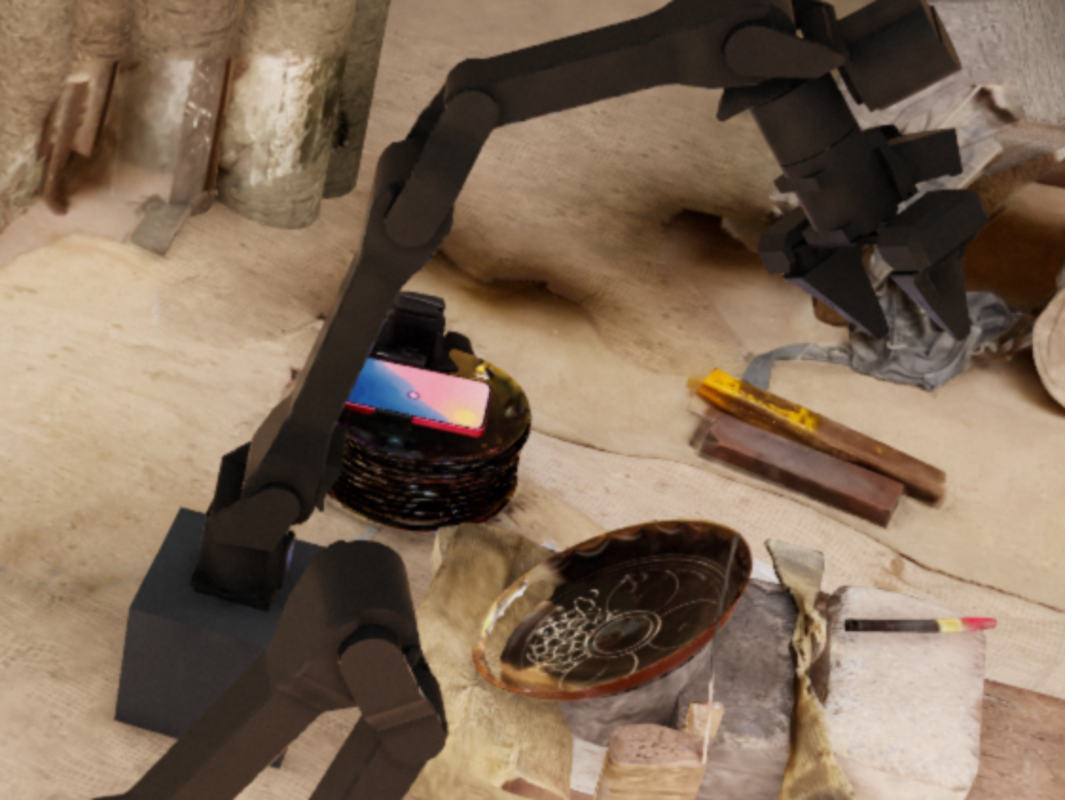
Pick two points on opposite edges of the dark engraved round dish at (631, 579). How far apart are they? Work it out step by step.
Physical size: about 20.1 cm
Edge pixels: (477, 670), (752, 552)
Apparent size = sqrt((752 - 477)^2 + (670 - 552)^2) = 299 px
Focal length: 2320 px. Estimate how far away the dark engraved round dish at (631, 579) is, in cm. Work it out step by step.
Depth = focal length * physical size / apparent size = 2320 * 20.1 / 299 = 156.0 cm
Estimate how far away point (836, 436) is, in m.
2.348
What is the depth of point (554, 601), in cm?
165.8
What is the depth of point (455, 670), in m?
1.565
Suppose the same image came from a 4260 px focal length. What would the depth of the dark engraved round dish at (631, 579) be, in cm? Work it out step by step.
Depth = focal length * physical size / apparent size = 4260 * 20.1 / 299 = 286.4 cm
